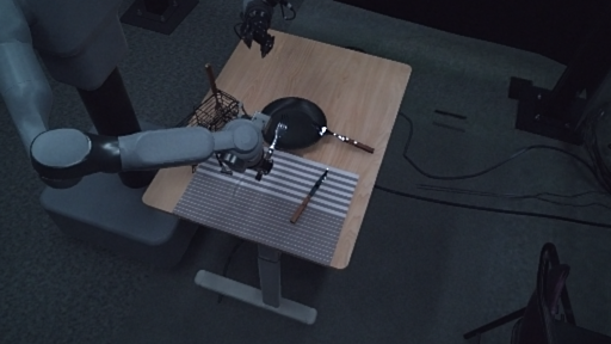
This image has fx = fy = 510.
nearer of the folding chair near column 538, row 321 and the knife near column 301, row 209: the folding chair
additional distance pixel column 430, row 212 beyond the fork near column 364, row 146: 0.59 metres
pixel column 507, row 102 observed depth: 2.48 metres
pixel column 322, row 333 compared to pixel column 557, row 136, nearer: pixel column 322, row 333
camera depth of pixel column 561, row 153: 2.31 metres
